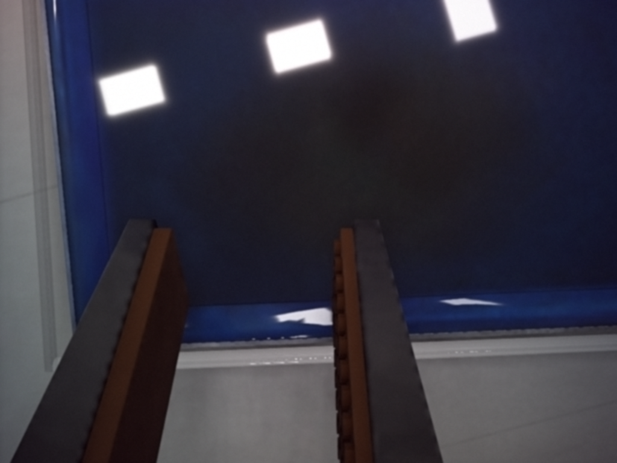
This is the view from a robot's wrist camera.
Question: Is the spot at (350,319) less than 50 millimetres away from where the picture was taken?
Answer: no

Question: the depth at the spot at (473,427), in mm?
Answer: That's 140 millimetres.

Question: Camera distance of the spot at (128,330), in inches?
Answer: The camera is 3.0 inches from the spot at (128,330).

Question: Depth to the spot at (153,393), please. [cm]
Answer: Depth: 8.1 centimetres.

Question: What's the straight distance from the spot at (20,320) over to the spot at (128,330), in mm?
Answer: I get 78 millimetres.

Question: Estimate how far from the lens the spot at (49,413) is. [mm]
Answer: Roughly 66 millimetres.

